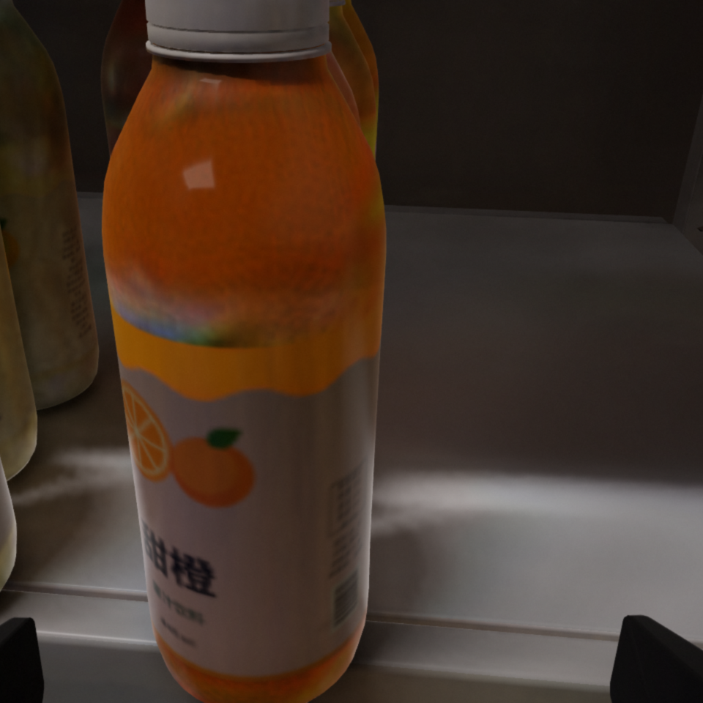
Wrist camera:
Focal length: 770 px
Laterally, the orange juice bottle at (235, 265) lies away from the gripper tips by 1.8 centimeters left.
To bring the tool in line with the point at (645, 359), nudge it right.
I need to move sideways to line up with the point at (652, 471), and the move is 14.3 centimeters right.
In the gripper frame, the vertical correction needed to align with the orange juice bottle at (235, 265) is 3.8 centimeters up.
